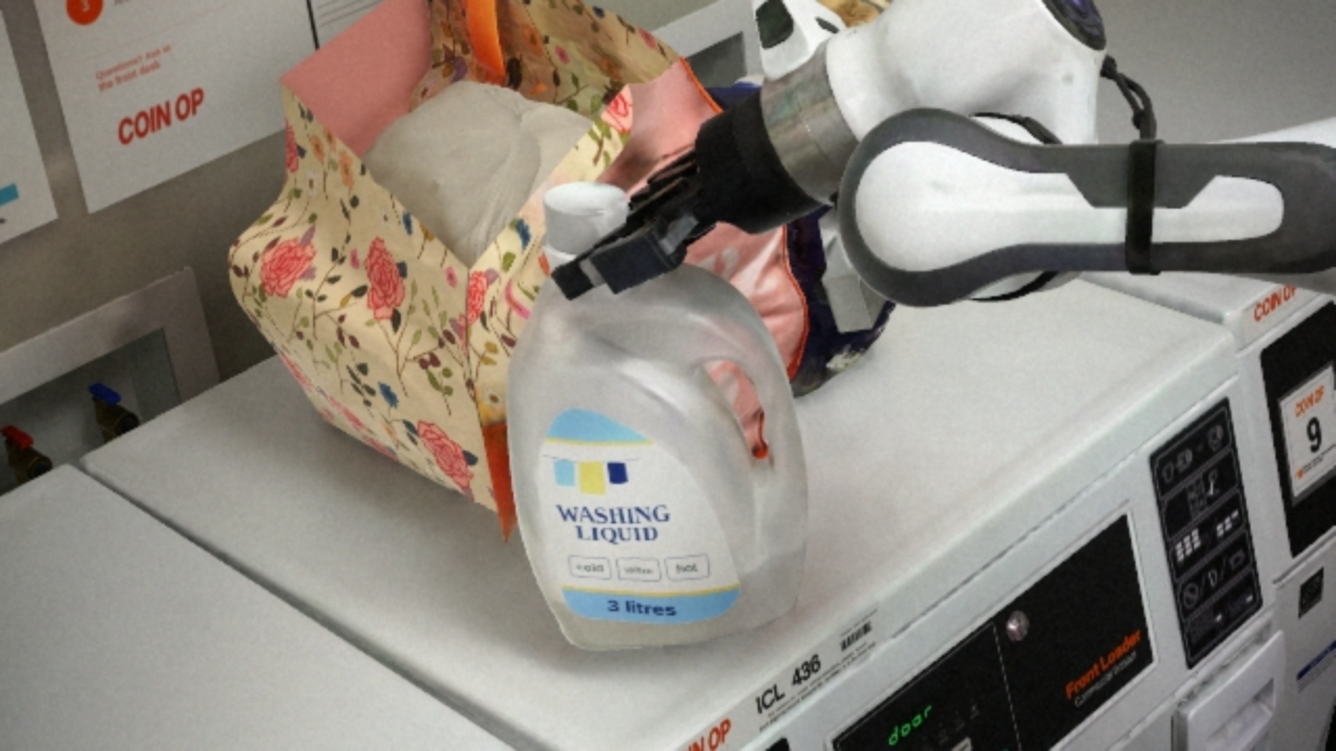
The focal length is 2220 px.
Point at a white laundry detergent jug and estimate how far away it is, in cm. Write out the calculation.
Location: (602, 510)
Edges: (511, 470), (803, 442)
Apparent span = sqrt((803 - 511)^2 + (470 - 442)^2) = 293 px
True span ≈ 18.5 cm
Distance from the camera = focal length * true span / apparent span = 2220 * 18.5 / 293 = 140.2 cm
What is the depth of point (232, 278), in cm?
167.9
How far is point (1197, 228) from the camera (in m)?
1.046
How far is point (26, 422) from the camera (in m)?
2.018
